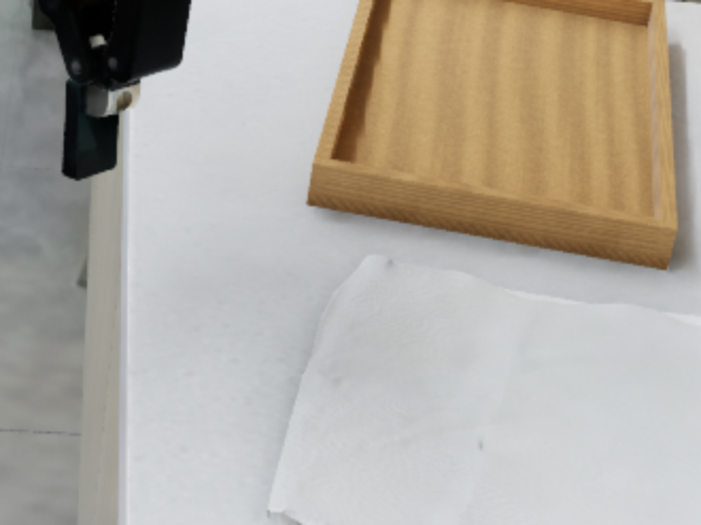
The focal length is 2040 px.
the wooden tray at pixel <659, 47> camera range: 123.2 cm
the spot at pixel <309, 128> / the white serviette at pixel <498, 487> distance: 33.4 cm
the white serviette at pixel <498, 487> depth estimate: 85.6 cm
